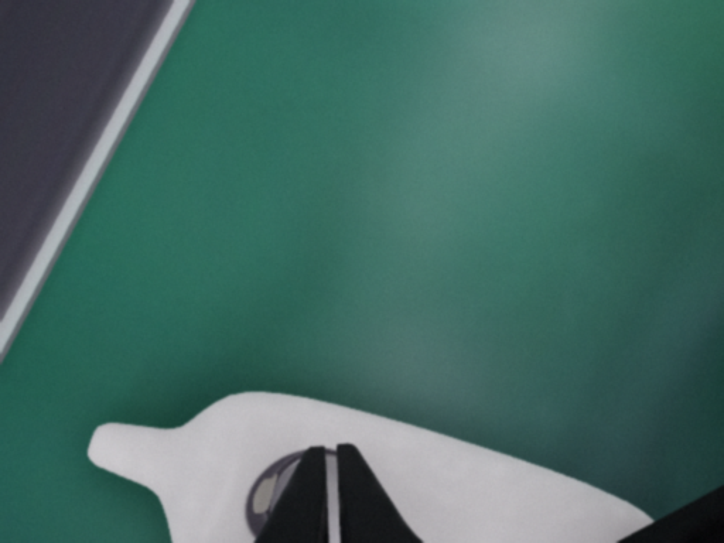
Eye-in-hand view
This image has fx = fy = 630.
(1) Say the depth of the spot at pixel (379, 478).
(A) 25 centimetres (B) 12 centimetres
Solution: B
(2) Find the depth of the spot at pixel (666, 539).
(A) 16 centimetres (B) 11 centimetres
Solution: B
(3) Can you estimate how far the spot at pixel (255, 519) is from the spot at pixel (666, 539)?
(A) 7 centimetres (B) 38 centimetres (C) 12 centimetres (D) 22 centimetres
Solution: A
(4) how far apart the spot at pixel (379, 478) and the spot at pixel (488, 470)
(A) 2 centimetres (B) 11 centimetres (C) 4 centimetres (D) 6 centimetres
Solution: A
(5) What's the depth of the spot at pixel (426, 468) in this frame?
(A) 21 centimetres (B) 12 centimetres (C) 36 centimetres
Solution: B
